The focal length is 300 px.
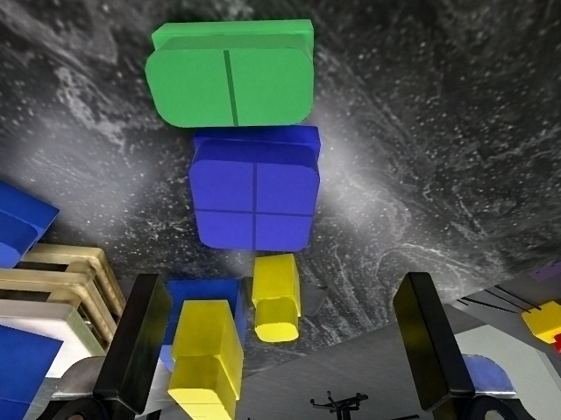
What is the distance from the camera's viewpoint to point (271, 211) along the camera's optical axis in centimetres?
15.2

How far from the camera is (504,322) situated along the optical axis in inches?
27.68

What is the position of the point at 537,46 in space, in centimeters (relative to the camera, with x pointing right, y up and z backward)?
(11.5, 7.3, -13.3)

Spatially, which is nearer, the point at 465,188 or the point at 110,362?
the point at 110,362

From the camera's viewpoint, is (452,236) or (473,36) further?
(452,236)

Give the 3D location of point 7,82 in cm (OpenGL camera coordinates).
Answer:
(-13.2, 6.2, -14.5)

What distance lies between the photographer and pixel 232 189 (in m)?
0.143

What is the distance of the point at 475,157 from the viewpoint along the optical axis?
173 mm

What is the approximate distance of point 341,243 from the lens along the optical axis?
22.6cm

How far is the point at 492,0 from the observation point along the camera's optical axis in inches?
4.80

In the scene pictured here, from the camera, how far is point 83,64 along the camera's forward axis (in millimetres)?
139

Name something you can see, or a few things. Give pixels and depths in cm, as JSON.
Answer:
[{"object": "green toy brick", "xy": [229, 66], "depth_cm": 10.5}, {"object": "small yellow toy brick", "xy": [284, 295], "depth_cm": 20.8}, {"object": "blue toy brick", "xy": [243, 171], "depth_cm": 13.5}]

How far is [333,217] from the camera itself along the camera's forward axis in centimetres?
20.7

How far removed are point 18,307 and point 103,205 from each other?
0.265 ft

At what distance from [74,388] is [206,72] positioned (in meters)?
0.104

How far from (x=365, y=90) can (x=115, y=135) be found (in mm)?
134

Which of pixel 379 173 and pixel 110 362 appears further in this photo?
pixel 379 173

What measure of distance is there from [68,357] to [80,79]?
0.204m
